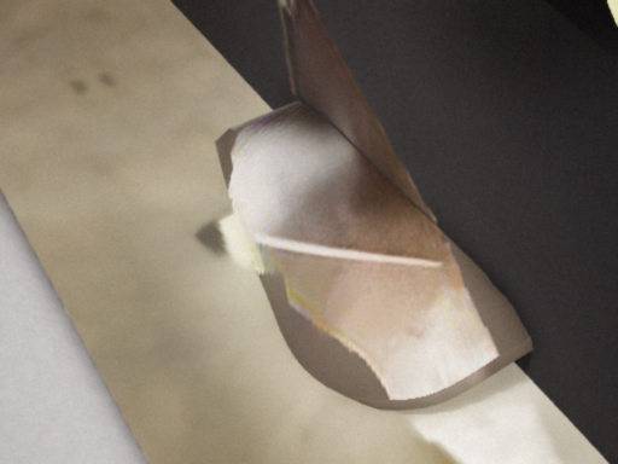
(1) If you measured straight from the point at (x=283, y=163) to the point at (x=394, y=273) with a ruler, what would you get? Roughly is fine.
Solution: 13cm
(2) what depth is the point at (x=394, y=273) at
Roughly is fine.
Solution: 108cm
(3) I want to know how far the point at (x=483, y=371) is from the camera. Roughly is fine.
Solution: 106cm
